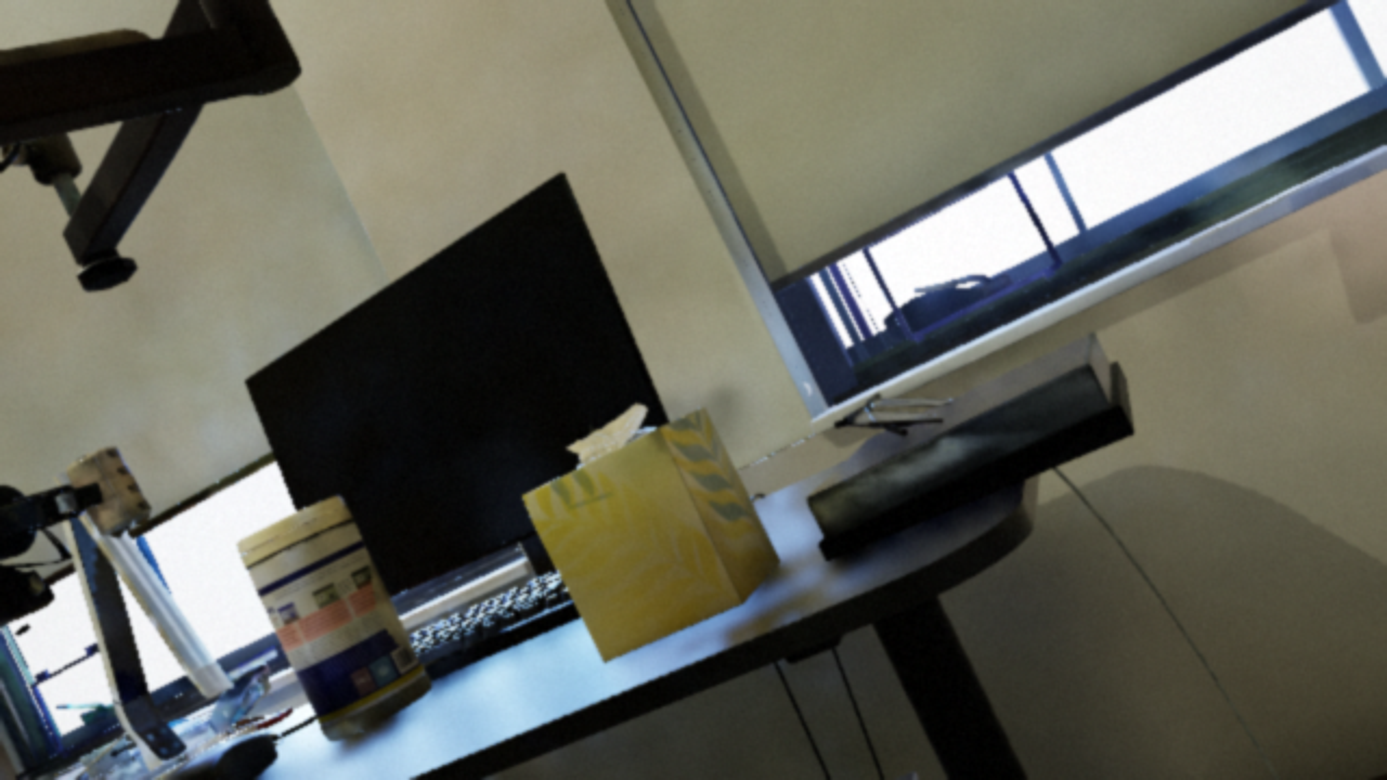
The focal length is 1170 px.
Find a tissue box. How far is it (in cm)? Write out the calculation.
Pixel: (655, 499)
Edge pixels: (601, 429), (696, 623)
Size in the image = sqrt((696 - 601)^2 + (623 - 429)^2) = 216 px
Real size: about 14.6 cm
Distance from the camera = focal length * real size / size in the image = 1170 * 14.6 / 216 = 79.1 cm
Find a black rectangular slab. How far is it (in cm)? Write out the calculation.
Pixel: (991, 406)
Edge pixels: (810, 507), (1109, 366)
Size in the image = sqrt((1109 - 810)^2 + (507 - 366)^2) = 331 px
Real size: about 21.1 cm
Distance from the camera = focal length * real size / size in the image = 1170 * 21.1 / 331 = 74.6 cm
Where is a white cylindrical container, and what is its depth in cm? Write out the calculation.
Pixel: (306, 609)
Edge pixels: (286, 517), (383, 719)
Size in the image = sqrt((383 - 286)^2 + (719 - 517)^2) = 224 px
Real size: about 20.6 cm
Distance from the camera = focal length * real size / size in the image = 1170 * 20.6 / 224 = 107.6 cm
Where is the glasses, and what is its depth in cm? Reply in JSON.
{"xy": [900, 421], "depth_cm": 78.9}
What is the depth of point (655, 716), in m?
1.681
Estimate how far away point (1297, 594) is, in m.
1.394
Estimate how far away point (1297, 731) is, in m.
1.413
